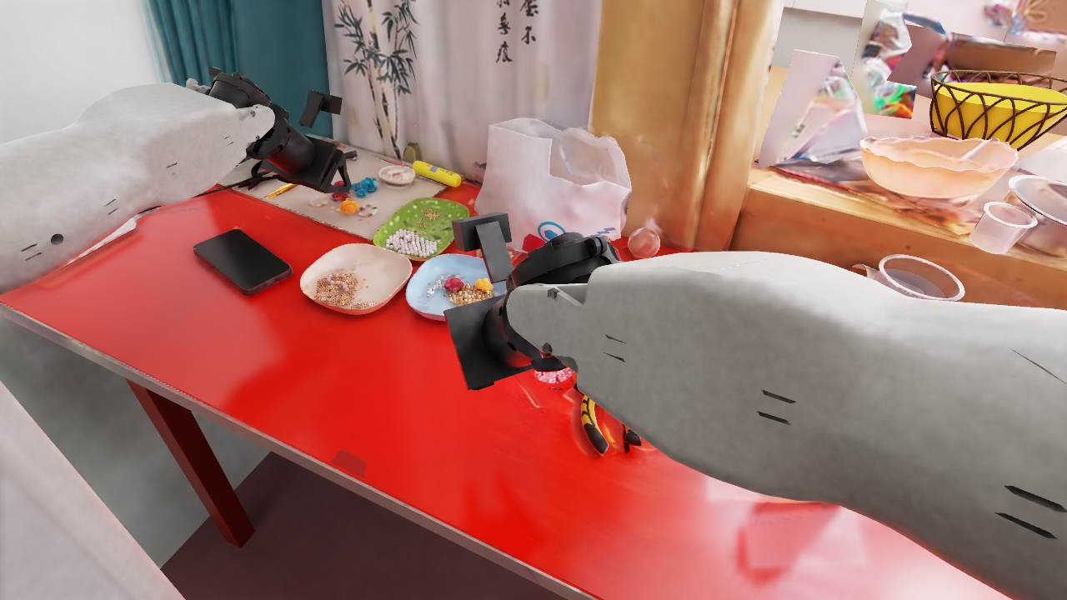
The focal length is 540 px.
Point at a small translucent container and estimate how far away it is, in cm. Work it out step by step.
Location: (991, 236)
Endpoints: (991, 253), (1015, 205)
Size in the image = √((1015 − 991)² + (253 − 205)²) = 54 px
Actual size ≈ 6.7 cm
Distance from the camera = focal length × actual size ÷ size in the image = 540 × 6.7 ÷ 54 = 67.0 cm
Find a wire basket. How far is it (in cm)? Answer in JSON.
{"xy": [1024, 120], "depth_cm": 81.2}
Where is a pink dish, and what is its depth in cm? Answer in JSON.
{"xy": [388, 278], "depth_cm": 77.7}
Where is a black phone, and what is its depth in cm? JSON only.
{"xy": [262, 268], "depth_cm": 76.1}
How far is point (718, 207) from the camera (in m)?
0.81
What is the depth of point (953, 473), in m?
0.17
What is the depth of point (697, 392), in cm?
22.9
